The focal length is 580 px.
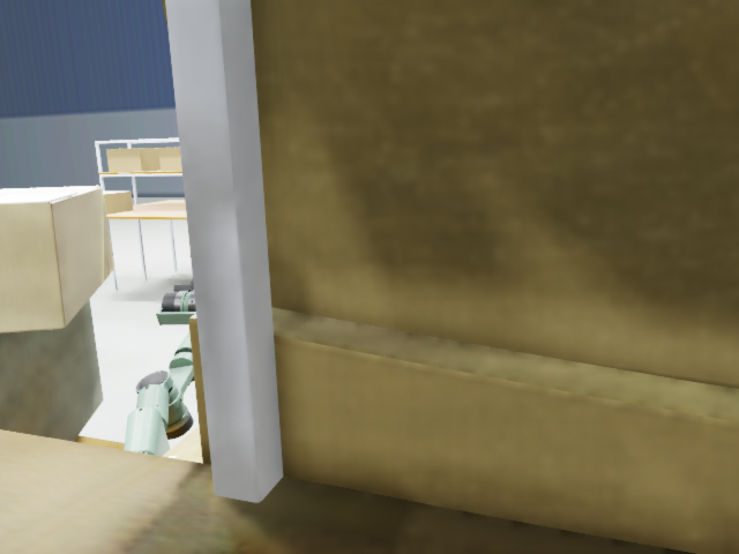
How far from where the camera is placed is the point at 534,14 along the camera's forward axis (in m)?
0.217

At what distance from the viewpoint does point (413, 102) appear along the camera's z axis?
245 mm

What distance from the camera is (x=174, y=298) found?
48.03 inches

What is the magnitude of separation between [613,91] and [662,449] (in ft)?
0.447

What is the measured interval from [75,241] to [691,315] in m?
0.890

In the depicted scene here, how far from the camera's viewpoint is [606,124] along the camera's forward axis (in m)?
0.220

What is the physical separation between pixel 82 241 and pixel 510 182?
2.902 feet

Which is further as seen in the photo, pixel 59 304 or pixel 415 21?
pixel 59 304

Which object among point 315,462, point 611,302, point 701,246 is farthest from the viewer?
point 315,462

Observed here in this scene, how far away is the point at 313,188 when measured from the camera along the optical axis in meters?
0.278

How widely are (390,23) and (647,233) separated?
0.437 feet

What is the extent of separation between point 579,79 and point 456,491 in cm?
17.8

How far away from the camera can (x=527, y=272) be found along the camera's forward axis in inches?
9.91

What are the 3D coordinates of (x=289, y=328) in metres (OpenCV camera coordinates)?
(-0.039, 0.025, 0.284)

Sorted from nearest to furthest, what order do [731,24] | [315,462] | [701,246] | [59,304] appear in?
[731,24] < [701,246] < [315,462] < [59,304]

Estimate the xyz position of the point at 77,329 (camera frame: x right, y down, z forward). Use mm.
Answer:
(-554, 100, 1116)

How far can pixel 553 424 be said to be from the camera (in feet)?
0.763

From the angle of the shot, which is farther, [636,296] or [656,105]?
[636,296]

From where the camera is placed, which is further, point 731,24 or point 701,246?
point 701,246

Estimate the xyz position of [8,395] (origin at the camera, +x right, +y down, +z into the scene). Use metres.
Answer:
(-0.513, 0.168, 0.836)

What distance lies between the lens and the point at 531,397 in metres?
0.233

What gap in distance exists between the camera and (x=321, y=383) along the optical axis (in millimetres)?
270

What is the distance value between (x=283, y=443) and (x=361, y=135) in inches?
6.01
